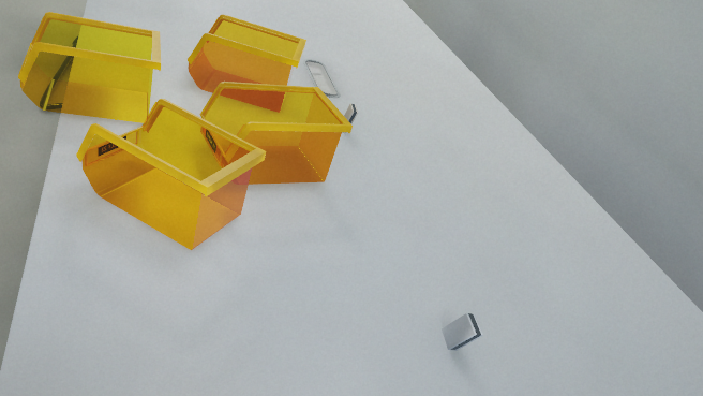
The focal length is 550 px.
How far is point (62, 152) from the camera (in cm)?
91.3
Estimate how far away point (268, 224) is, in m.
0.91
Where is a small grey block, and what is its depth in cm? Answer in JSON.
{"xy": [464, 330], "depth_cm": 78.0}
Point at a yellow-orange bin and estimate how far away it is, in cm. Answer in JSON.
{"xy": [109, 68], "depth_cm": 96.3}
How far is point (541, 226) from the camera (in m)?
1.16
